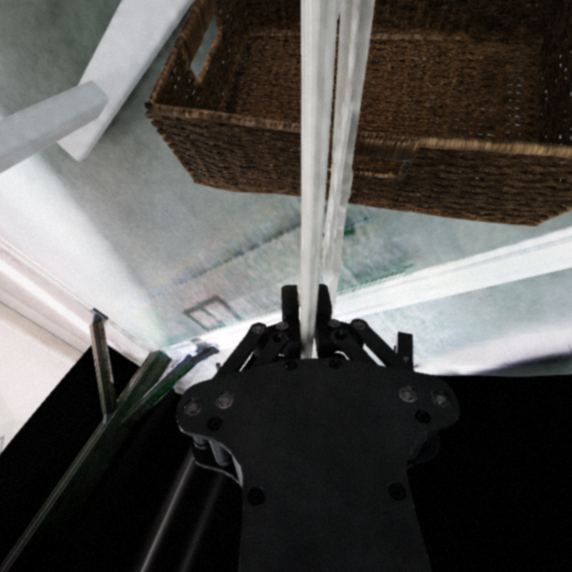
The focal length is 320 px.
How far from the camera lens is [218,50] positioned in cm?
36.2

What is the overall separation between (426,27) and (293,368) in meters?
0.459

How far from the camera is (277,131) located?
249 millimetres

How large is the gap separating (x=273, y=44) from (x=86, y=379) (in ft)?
4.504

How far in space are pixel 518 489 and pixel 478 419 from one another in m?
0.145

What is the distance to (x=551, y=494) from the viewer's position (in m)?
0.603

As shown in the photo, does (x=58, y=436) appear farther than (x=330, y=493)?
Yes

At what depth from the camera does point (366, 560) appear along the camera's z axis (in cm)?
7.3

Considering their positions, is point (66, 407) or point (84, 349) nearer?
point (66, 407)

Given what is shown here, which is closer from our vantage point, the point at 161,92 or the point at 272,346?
the point at 272,346

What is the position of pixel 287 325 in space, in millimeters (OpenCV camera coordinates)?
(1, 17, 138)

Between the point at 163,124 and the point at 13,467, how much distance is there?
4.556 ft

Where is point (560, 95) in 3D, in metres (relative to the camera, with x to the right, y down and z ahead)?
(0.258, -0.178, 0.305)

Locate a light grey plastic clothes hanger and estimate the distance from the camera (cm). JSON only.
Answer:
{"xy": [313, 128], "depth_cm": 6.8}

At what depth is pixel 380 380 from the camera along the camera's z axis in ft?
0.362

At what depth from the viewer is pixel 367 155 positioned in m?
0.247

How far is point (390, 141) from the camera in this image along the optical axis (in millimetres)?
225

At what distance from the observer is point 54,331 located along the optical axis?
1526 mm
